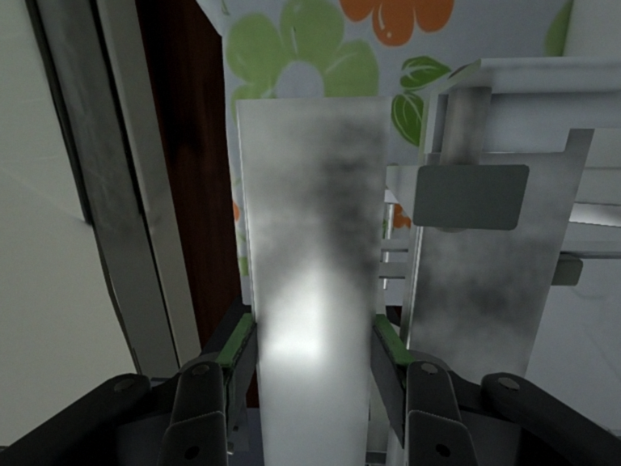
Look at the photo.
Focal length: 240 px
Any idea how far the surface at (303, 221) is from the surface at (239, 103), in cm? Digits only.
4.7

Any idea how far the surface at (565, 243) is from the surface at (422, 371), in cm? Digits only.
9.9

Any idea how far the surface at (365, 261) is from the surface at (255, 341), in cm? Digits only.
6.0

Compare the depth of the surface at (255, 341) and the surface at (239, 103). Which is farther?
surface at (255, 341)

Is the surface at (422, 371) more in the foreground than the surface at (303, 221)? Yes or no?
Yes

How far away from the viewer does the surface at (565, 243) sit, in cm? Digits only.
11.0

